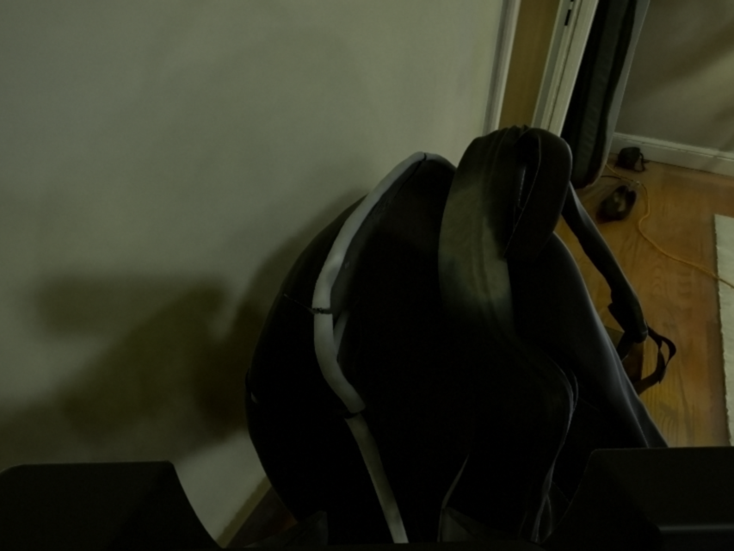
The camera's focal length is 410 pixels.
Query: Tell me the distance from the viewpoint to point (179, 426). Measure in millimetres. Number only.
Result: 342
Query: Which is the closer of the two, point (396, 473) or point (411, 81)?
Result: point (396, 473)
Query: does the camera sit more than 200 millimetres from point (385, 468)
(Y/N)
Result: Y
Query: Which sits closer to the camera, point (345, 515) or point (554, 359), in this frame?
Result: point (554, 359)
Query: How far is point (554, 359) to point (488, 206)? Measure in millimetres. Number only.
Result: 80
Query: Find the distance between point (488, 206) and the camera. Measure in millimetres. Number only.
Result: 200
